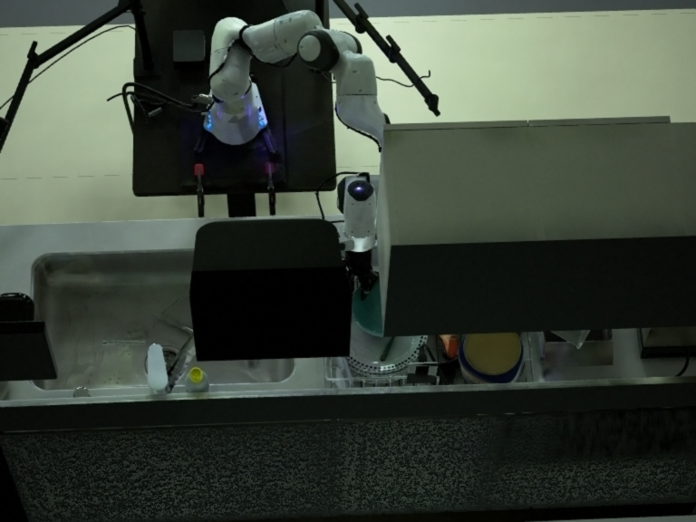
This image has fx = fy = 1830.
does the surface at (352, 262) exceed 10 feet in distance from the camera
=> yes
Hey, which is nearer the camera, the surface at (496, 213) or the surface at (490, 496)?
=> surface at (496, 213)
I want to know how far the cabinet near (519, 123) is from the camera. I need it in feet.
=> 14.1
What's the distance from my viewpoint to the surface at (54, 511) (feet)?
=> 17.9
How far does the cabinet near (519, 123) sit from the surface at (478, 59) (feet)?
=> 7.5
